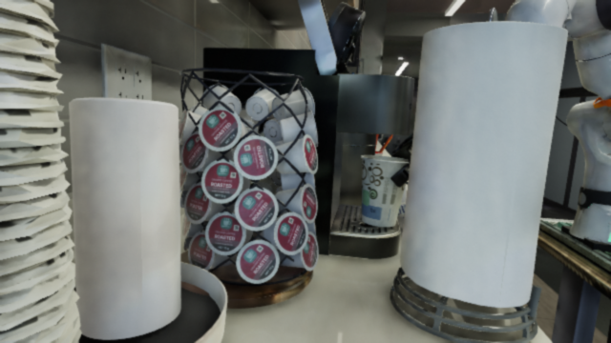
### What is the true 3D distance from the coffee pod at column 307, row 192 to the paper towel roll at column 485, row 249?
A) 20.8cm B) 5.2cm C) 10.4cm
A

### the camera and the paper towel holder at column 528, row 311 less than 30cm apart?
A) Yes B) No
B

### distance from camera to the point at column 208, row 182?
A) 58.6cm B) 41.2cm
B

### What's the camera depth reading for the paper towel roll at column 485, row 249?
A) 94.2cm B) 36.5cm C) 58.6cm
B

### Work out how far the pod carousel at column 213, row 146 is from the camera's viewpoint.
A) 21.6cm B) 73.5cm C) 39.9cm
C

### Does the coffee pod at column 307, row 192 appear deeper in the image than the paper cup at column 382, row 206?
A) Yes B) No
B

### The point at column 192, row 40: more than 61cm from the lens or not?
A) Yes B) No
A

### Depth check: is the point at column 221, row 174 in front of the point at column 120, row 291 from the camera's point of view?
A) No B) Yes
A

